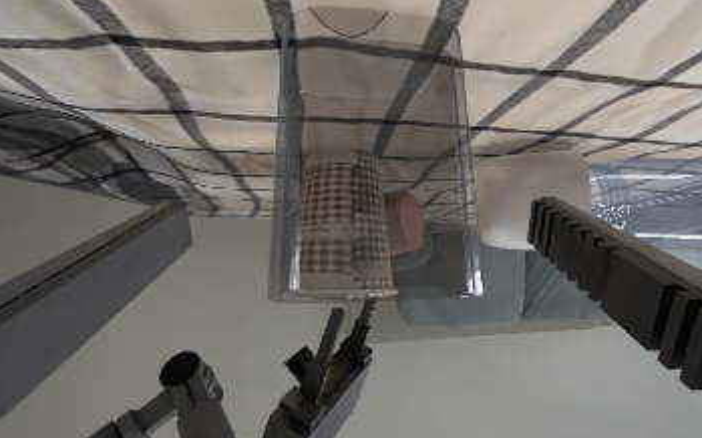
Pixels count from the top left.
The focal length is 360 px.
Operator: Could you tell me how far apart the clear cup at (365,177) and the spot at pixel (544,157) really are? A rough figure will do.
Robot: 0.17m
Operator: Can you tell me which is farther away, the spot at pixel (180,382) or the clear cup at (365,177)?
Robot: the spot at pixel (180,382)
Operator: Next, the distance between the spot at pixel (491,215) and the spot at pixel (75,262). A rough figure will do.
Robot: 0.21m
Operator: Distance of the spot at pixel (596,252) from the lens? A rough figure will do.
Robot: 0.07m
